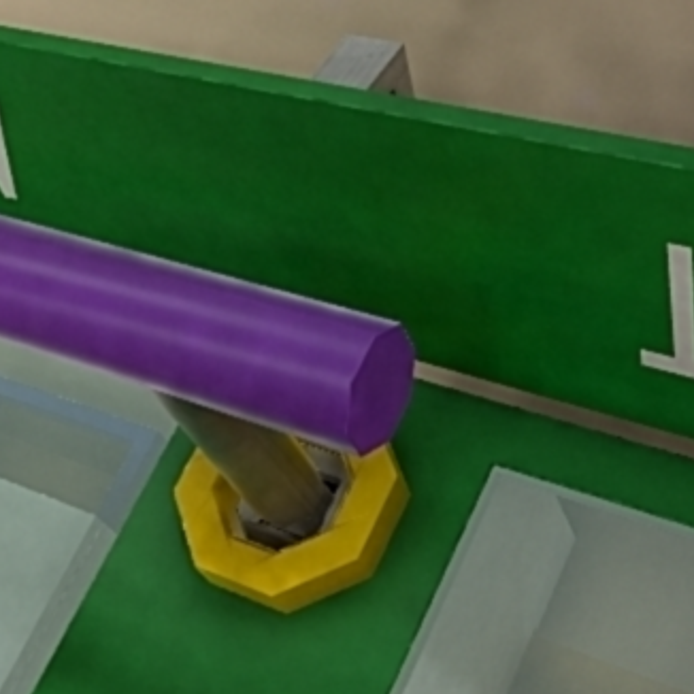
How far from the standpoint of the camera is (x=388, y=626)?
8.74 inches

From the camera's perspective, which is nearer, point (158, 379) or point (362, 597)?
point (158, 379)

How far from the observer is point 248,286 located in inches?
7.19

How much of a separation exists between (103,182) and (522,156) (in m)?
0.083

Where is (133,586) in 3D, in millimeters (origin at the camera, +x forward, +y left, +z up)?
(238, 34, -38)

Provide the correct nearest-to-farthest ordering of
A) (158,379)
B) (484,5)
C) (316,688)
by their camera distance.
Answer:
(158,379) → (316,688) → (484,5)

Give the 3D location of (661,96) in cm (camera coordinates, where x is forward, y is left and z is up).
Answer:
(31.7, -6.5, 5.2)

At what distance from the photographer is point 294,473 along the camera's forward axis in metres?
0.221

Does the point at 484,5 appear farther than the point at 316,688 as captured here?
Yes

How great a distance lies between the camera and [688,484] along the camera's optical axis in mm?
219

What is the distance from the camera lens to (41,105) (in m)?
0.241

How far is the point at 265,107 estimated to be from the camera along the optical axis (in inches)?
8.38

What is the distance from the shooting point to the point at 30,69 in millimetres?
235

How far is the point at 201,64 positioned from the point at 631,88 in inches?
5.18

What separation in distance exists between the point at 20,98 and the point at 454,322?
0.264 feet

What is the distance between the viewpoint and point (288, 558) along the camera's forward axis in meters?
0.225

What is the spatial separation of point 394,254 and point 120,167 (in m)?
0.051

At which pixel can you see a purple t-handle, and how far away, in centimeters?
[339, 377], 16.8 centimeters
